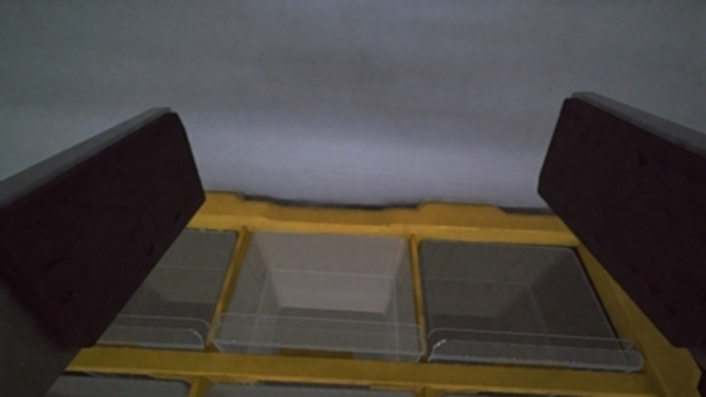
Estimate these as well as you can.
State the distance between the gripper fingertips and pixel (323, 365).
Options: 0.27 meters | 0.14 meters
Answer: 0.14 meters
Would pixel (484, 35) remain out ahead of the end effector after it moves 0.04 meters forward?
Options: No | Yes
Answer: Yes
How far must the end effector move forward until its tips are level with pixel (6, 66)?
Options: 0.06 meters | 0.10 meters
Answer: 0.10 meters
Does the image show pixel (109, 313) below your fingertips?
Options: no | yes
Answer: yes
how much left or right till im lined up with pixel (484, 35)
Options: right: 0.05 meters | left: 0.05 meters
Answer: right: 0.05 meters
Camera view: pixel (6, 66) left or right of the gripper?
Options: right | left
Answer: left
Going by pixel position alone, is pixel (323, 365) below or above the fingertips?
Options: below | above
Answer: below
